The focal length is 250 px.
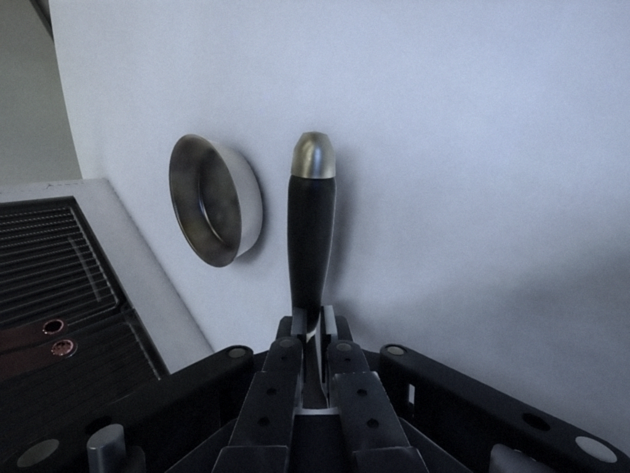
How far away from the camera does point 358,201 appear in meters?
0.13

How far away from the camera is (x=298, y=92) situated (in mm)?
136

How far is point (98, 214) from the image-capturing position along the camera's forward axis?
0.35 m

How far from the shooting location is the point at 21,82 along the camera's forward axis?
0.74m

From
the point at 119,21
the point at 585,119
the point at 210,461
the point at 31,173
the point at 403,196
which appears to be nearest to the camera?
the point at 210,461

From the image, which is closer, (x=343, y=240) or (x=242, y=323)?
(x=343, y=240)

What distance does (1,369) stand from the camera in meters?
0.21

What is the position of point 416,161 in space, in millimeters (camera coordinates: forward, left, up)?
(108, -43, 32)

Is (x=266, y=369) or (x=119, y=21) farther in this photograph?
(x=119, y=21)

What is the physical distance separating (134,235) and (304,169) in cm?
35.6

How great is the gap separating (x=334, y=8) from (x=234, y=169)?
0.09 m

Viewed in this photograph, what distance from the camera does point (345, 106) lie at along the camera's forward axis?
121 millimetres

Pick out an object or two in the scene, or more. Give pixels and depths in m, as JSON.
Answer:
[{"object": "metal bowl", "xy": [214, 198], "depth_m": 0.210}, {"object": "black utensil", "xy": [317, 164], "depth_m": 0.099}]

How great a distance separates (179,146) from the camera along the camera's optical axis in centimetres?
18.1

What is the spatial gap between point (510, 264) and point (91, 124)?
52.4cm

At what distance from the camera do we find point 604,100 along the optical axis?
72mm

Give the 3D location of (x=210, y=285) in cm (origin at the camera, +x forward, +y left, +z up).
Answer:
(26.4, 11.0, -5.1)

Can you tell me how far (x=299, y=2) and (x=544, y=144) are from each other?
124 mm
